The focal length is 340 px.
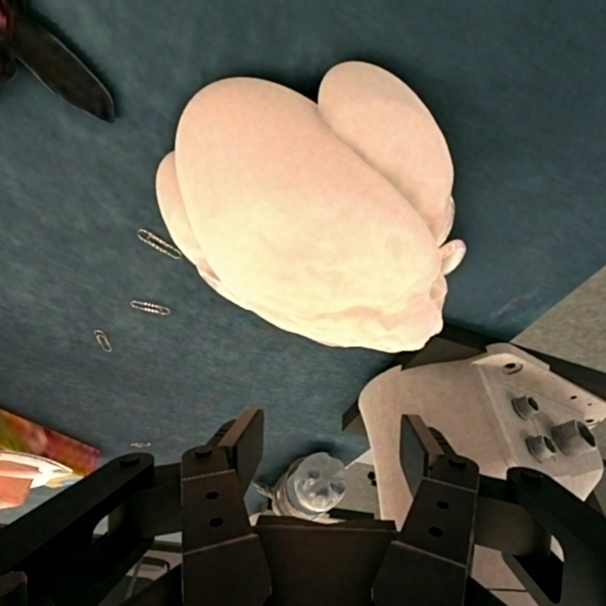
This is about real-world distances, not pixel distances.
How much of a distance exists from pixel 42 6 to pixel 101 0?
0.024m

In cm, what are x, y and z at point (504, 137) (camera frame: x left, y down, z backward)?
(-9.8, -7.9, -15.9)

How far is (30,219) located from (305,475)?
1.137 feet

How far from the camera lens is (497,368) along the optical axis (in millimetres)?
248

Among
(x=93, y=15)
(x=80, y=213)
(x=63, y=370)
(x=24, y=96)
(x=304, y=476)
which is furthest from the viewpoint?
(x=304, y=476)

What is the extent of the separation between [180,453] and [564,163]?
0.512 metres

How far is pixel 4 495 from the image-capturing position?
41.1 centimetres

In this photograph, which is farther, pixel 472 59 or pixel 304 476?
pixel 304 476

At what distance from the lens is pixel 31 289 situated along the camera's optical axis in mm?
271

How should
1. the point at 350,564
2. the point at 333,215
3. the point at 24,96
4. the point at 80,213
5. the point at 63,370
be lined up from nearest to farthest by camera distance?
1. the point at 350,564
2. the point at 333,215
3. the point at 24,96
4. the point at 80,213
5. the point at 63,370

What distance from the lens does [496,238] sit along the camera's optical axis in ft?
0.648

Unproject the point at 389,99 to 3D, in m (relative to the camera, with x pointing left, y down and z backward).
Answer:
(-0.034, -0.077, -0.129)

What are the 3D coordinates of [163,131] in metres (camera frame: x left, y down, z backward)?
(0.066, -0.083, -0.178)

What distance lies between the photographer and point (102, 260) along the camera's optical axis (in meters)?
0.243

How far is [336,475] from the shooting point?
40.8cm

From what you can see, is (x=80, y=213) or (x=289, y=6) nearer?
(x=289, y=6)

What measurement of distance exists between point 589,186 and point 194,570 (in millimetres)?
228

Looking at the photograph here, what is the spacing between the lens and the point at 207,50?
15.2 cm

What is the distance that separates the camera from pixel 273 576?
6.1 centimetres

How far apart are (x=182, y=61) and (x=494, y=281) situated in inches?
8.30

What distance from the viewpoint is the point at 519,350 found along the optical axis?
0.243 metres

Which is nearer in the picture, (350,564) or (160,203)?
(350,564)

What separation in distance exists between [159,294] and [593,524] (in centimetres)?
25.9
